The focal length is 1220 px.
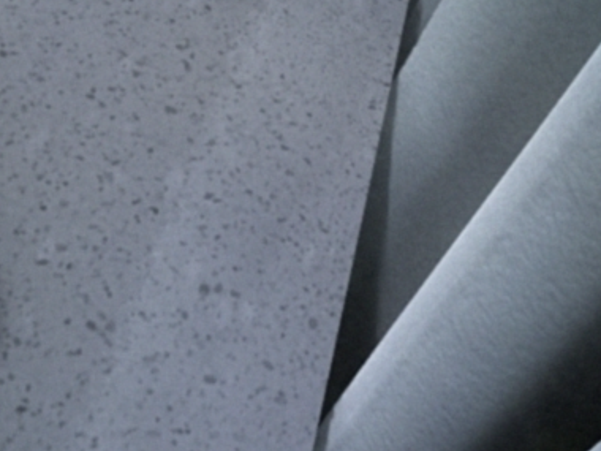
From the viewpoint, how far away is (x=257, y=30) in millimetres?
389

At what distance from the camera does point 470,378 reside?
0.261m

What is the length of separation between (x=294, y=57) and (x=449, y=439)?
0.158 m

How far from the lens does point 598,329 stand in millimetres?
236

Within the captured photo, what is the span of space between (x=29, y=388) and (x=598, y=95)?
13.7 centimetres

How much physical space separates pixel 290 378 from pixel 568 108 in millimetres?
103

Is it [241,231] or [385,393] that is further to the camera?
[241,231]

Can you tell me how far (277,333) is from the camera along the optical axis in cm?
31.0

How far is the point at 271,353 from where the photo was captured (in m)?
0.304

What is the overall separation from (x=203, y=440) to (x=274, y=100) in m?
0.126

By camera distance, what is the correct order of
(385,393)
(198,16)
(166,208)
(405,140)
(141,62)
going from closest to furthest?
1. (385,393)
2. (166,208)
3. (141,62)
4. (198,16)
5. (405,140)

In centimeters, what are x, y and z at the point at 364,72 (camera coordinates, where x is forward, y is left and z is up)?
(39.7, -2.1, 4.9)

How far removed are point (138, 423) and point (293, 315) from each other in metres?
0.057

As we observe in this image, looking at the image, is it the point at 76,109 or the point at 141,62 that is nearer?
the point at 76,109

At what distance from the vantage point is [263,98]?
36.9cm

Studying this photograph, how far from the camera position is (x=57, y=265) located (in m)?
0.297

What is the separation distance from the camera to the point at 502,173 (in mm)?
368

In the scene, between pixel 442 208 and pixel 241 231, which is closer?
pixel 241 231

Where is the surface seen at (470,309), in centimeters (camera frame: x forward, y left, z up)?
(25.8, -3.6, -1.8)

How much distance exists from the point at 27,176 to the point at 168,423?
7.8cm

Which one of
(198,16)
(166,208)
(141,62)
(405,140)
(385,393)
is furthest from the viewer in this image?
(405,140)

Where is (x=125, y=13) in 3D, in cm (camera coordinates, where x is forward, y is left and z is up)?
(37.0, 5.3, 6.4)

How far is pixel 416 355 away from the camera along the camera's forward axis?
27.4 cm
